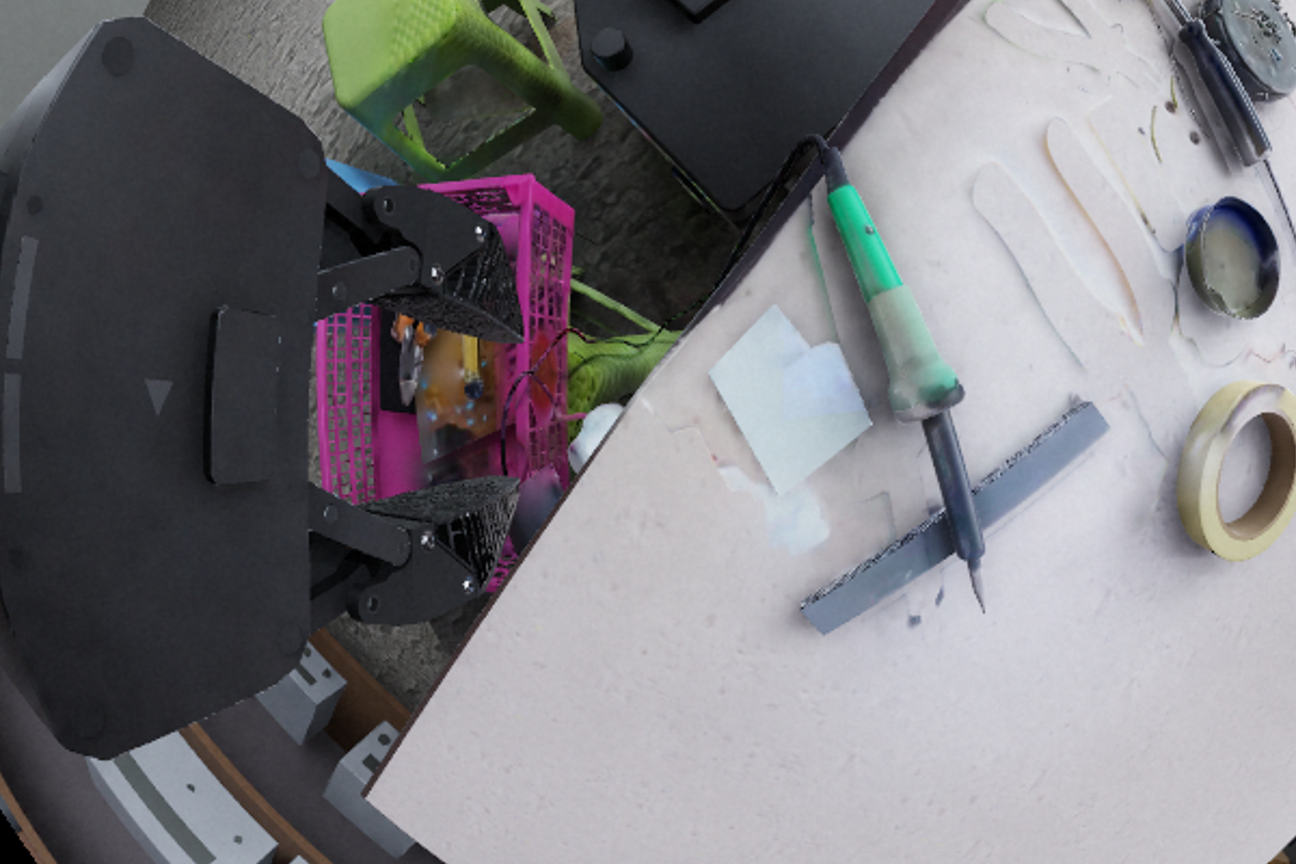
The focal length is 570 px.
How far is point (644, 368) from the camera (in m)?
0.754
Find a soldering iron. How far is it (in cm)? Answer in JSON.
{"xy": [891, 309], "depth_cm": 22.7}
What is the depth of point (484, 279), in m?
0.148
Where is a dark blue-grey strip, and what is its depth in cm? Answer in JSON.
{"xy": [906, 551], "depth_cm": 24.3}
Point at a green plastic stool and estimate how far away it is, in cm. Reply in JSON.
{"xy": [398, 3], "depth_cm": 66.3}
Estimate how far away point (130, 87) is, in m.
0.033
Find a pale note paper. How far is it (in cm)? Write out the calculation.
Location: (813, 411)
Endpoints: (753, 325), (829, 457)
Apparent size = sqrt((829 - 753)^2 + (457 - 325)^2) = 152 px
Real size: about 7.0 cm
Depth = focal length * real size / apparent size = 570 * 7.0 / 152 = 26.2 cm
